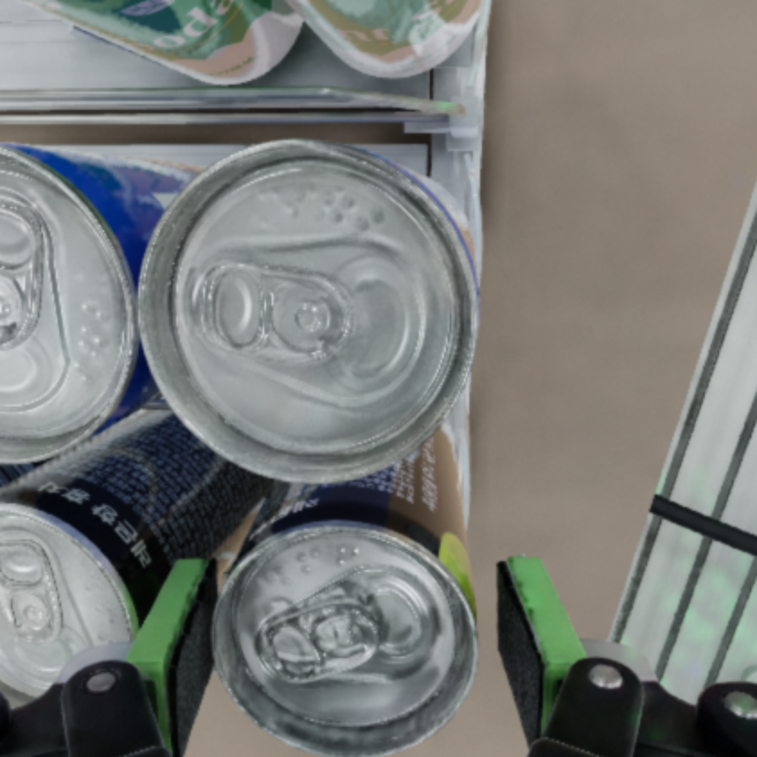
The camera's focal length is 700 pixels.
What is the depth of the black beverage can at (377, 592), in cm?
13.6
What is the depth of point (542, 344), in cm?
24.4
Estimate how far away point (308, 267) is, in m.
0.107
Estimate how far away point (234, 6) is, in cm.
16.4
